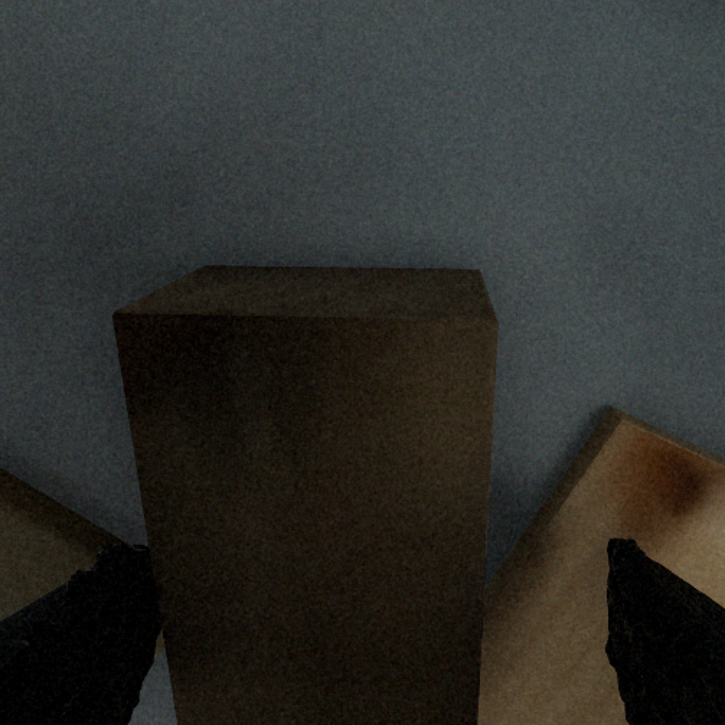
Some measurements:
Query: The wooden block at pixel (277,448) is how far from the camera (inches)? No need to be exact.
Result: Somewhere near 3 in.
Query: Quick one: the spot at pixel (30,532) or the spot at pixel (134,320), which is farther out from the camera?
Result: The spot at pixel (30,532), by depth.
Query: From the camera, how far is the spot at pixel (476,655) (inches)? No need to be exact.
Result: Maybe 3 in.
